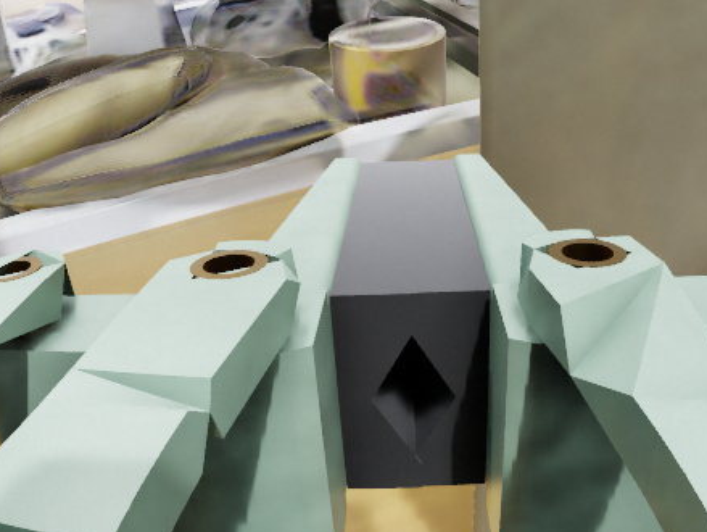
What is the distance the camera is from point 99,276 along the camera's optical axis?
1.257ft

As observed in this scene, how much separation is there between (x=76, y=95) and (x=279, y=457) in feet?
1.494

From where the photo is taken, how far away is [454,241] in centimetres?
7.1

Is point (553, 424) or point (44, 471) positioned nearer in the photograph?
point (44, 471)

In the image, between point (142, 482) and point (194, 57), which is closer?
point (142, 482)

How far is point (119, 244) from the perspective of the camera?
408 mm

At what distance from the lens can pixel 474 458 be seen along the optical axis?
0.215 ft

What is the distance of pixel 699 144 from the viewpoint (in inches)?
3.96

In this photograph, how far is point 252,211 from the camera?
424 mm

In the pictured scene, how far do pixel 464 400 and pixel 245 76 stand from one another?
0.515 metres

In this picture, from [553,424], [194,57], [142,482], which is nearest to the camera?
[142,482]

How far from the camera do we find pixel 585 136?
0.365 feet

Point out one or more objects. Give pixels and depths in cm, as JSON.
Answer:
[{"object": "tape roll", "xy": [409, 52], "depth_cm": 44.8}]

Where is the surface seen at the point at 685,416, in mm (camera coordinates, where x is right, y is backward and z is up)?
(15, -30, -7)

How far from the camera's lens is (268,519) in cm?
5.4

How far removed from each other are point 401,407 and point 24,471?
46mm

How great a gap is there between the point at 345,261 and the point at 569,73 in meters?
0.061

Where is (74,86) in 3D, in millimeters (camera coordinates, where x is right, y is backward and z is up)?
(-198, -456, 125)
